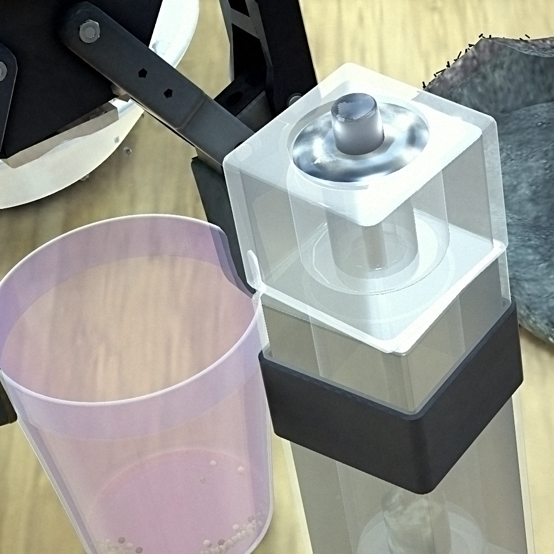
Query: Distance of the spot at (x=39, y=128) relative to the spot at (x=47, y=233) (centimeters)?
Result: Looks like 19.5 cm.
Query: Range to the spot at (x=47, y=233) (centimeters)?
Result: The spot at (x=47, y=233) sits about 68.3 cm away.
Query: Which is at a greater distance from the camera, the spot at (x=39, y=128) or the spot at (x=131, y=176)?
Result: The spot at (x=131, y=176) is more distant.
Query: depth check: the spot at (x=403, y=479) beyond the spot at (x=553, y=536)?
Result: no
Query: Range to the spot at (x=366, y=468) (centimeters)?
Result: The spot at (x=366, y=468) sits about 47.8 cm away.
